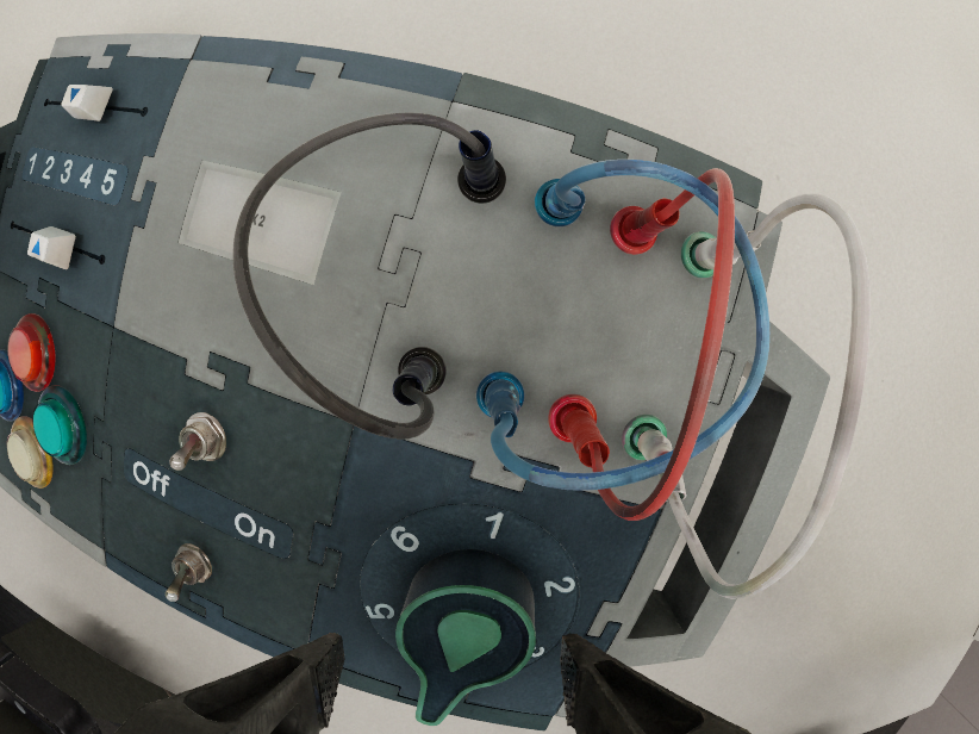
<question>lateral/vertical alignment correction for the point at x=779, y=677</question>
<answer>22.4cm to the right; 16.7cm down</answer>
<question>Compute the displacement from the fingertips to the point at x=388, y=196 in the end-effector frame.</question>
<answer>1.8cm to the left; 13.0cm up; 3.5cm forward</answer>
<question>What planar move lines the claw up with the point at x=454, y=567, no forward motion?</question>
<answer>0.1cm to the right; 2.2cm up</answer>
<question>How far forward of the tool tip is the point at x=454, y=567, along the tool axis?</question>
<answer>2.3cm</answer>
<question>Along the approach axis, how far is the point at x=779, y=677 ahead of the jaws?</question>
<answer>11.8cm</answer>
